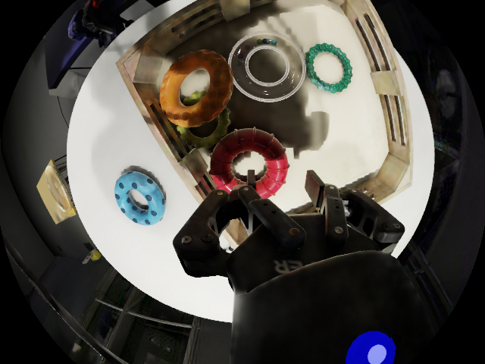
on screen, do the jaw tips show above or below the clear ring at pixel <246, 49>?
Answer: In the 2D image, the jaw tips are below the clear ring at pixel <246, 49>.
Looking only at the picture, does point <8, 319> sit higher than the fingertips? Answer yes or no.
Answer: No.
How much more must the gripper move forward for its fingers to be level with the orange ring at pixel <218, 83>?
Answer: 0.8 centimetres or so.
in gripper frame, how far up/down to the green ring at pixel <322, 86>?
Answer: The up/down move of the end effector in its own frame that lines it up with the green ring at pixel <322, 86> is 9.6 centimetres up.
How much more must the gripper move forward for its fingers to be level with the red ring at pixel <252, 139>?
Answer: Close to 2.1 centimetres.
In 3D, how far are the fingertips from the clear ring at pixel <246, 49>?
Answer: Estimated at 13.7 centimetres.
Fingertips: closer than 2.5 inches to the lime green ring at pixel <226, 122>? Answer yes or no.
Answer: No
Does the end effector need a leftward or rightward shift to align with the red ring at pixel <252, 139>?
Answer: It's left for the red ring at pixel <252, 139>.
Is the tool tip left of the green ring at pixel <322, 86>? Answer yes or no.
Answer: Yes
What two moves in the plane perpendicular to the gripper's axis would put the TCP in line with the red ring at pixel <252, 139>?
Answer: Move 2.9 centimetres to the left and 3.2 centimetres up.
